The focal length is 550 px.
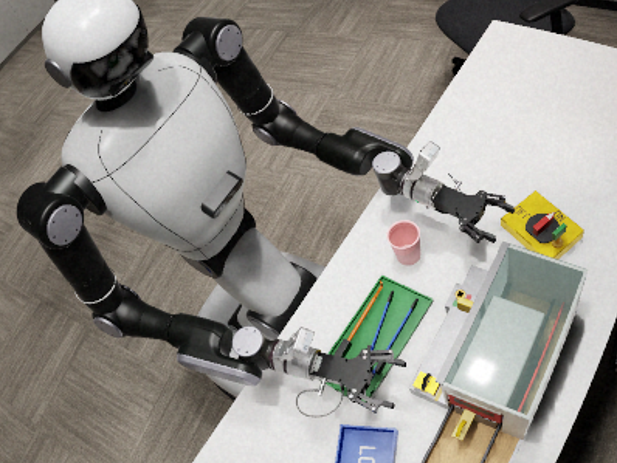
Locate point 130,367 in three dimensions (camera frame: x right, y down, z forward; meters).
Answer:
(-0.722, 0.552, 2.088)

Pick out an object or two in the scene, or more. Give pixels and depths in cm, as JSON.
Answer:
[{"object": "tray", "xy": [374, 315], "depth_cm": 108.3}, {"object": "pink cup", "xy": [410, 250], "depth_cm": 106.8}, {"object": "grey box", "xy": [506, 338], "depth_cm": 81.2}]

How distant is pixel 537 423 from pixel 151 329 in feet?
2.419

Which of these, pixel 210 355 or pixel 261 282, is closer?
pixel 210 355

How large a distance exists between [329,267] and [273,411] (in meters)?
0.335

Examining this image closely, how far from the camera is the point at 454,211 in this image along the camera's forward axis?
1011mm

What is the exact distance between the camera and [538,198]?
108.4 centimetres

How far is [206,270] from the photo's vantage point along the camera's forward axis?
121.0 cm

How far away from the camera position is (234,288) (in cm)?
126.3

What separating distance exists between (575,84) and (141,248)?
1.925m

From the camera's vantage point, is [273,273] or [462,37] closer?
[273,273]

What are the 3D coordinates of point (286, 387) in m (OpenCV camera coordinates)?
(-0.048, 0.311, 1.055)

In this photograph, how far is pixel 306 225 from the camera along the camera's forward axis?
2.230 metres

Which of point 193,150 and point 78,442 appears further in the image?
point 78,442

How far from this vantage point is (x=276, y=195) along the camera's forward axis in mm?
2367

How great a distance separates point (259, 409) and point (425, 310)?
15.09 inches

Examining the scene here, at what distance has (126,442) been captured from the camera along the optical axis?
6.254 feet

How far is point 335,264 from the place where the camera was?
3.883 feet
